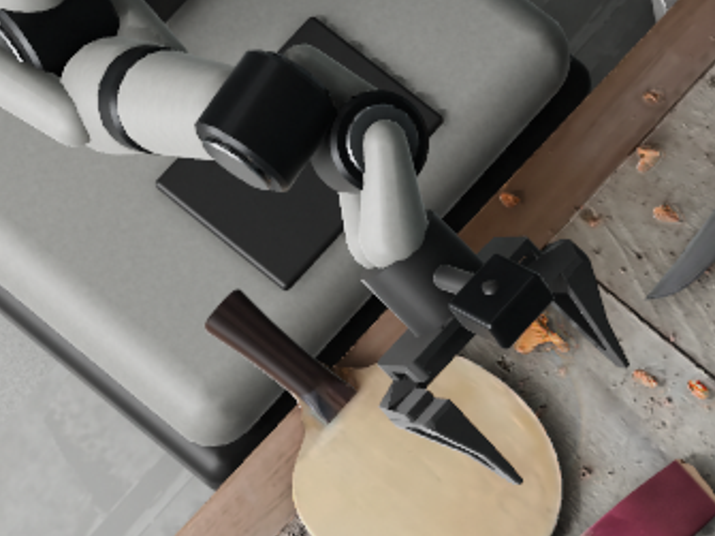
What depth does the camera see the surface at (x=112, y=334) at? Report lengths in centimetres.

334 cm.

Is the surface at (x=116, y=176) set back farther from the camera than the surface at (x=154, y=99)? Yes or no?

Yes.

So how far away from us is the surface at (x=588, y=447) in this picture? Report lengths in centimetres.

251 cm.

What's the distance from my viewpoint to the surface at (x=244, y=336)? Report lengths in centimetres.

253 cm.

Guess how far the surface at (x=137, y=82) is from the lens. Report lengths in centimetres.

236 cm.

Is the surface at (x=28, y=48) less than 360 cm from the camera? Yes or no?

Yes.

